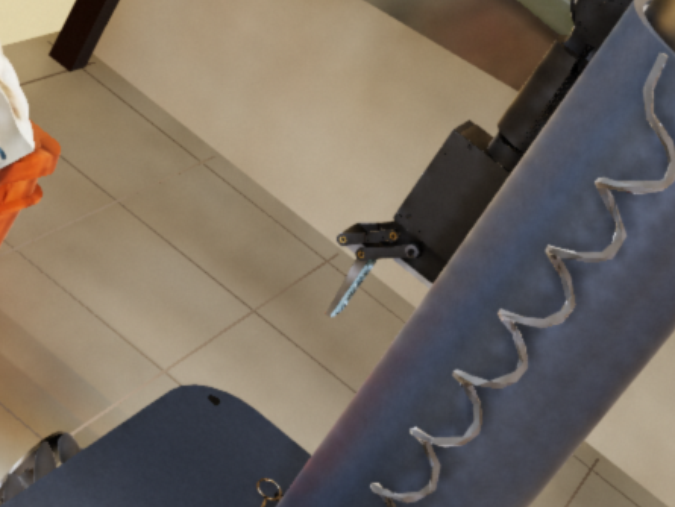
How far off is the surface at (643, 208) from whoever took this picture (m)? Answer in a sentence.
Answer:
Measured from the camera, the surface at (643, 208) is 1.00 m away.
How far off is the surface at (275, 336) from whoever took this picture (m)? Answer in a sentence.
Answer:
Measured from the camera, the surface at (275, 336) is 2.16 m away.
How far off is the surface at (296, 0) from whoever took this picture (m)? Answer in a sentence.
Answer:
Measured from the camera, the surface at (296, 0) is 2.38 m away.
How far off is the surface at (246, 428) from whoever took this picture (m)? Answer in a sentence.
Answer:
Measured from the camera, the surface at (246, 428) is 1.45 m away.
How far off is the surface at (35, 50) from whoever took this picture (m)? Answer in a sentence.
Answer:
Measured from the camera, the surface at (35, 50) is 2.45 m away.
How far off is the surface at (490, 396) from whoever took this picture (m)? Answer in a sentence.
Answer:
Measured from the camera, the surface at (490, 396) is 1.07 m away.
